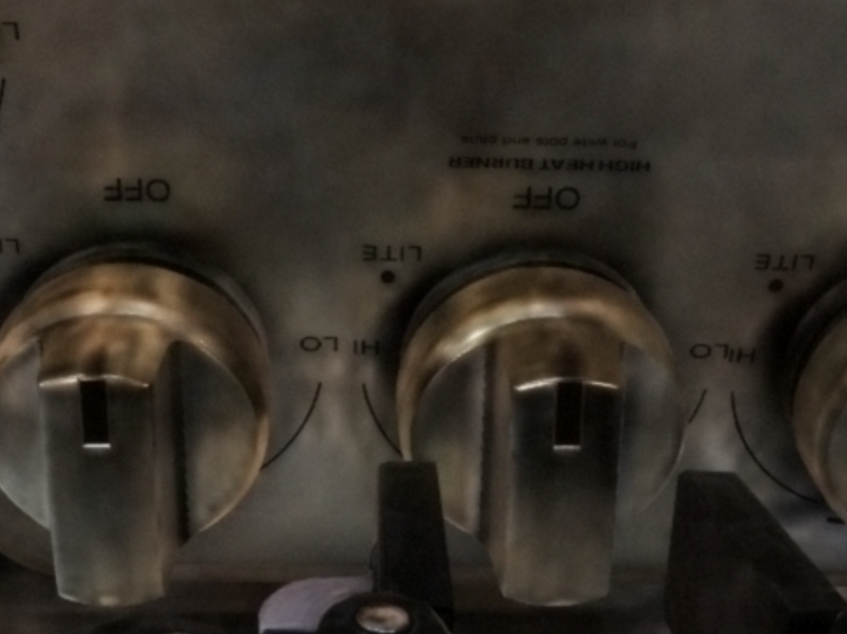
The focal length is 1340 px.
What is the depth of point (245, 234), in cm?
20.4
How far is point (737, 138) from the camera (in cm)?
19.9
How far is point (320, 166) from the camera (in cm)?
20.0
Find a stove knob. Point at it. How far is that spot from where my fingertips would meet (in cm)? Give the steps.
Where the fingertips would meet: pixel (552, 529), depth ≈ 17.0 cm
Stove knob: pixel (592, 407), depth ≈ 17.4 cm
Forward = object depth - fingertip depth = 17.4 - 17.0 = 0.4 cm
Right of the fingertips ≈ 0.6 cm
Down from the fingertips ≈ -1.5 cm
Distance = √(forward² + right² + down²) = √(0.4² + 0.6² + (-1.5)²) = 1.7 cm
